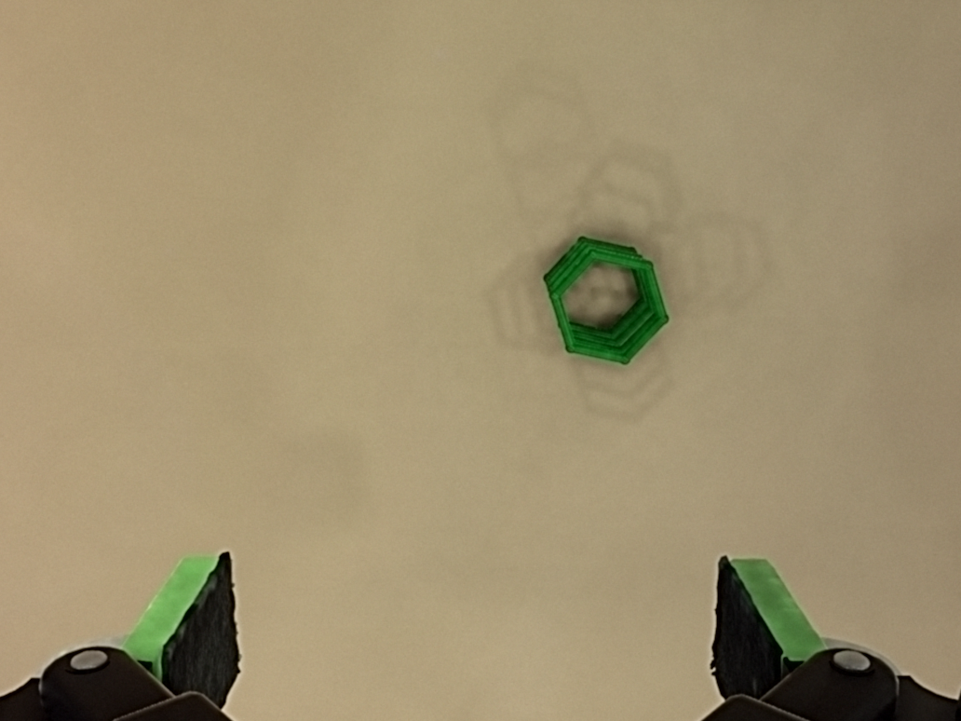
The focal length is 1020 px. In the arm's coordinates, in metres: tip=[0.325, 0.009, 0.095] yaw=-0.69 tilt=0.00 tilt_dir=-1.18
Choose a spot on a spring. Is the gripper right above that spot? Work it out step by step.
Spring: at (561, 278)
Going straight down, the gripper lands at: (486, 378)
Error right in the image: about 0.024 m
Error up in the image: about 0.038 m
Image right, in the arm's axes = (cos(yaw), sin(yaw)) = (cos(-0.69), sin(-0.69)) = (0.771, -0.637)
Image up, in the arm's axes = (-sin(yaw), cos(yaw)) = (0.637, 0.771)
Move = error right * image right + error up * image up = 0.024 * (0.771, -0.637) + 0.038 * (0.637, 0.771) = (0.043, 0.014) m
Target = tip + move = (0.325, 0.009) + (0.043, 0.014) = (0.368, 0.023) m
Length of the move = sqrt(0.043^2 + 0.014^2) = 0.045 m
Lined up (within 0.02 m)? 0.045 >= 0.02, so no
